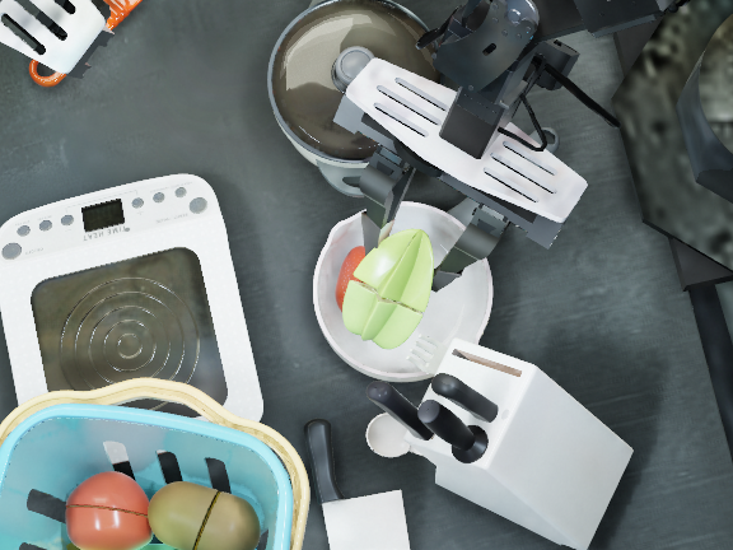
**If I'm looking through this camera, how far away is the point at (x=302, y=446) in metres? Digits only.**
1.24

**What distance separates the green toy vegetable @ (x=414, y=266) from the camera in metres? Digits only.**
1.18

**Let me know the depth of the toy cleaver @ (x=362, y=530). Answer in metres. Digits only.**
1.22

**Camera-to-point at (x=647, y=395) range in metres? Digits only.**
1.24

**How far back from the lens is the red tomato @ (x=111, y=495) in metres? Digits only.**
1.18

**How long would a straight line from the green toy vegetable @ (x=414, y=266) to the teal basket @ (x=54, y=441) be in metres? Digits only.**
0.24

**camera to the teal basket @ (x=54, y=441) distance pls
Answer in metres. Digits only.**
1.15

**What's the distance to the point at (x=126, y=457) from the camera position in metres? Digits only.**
1.21

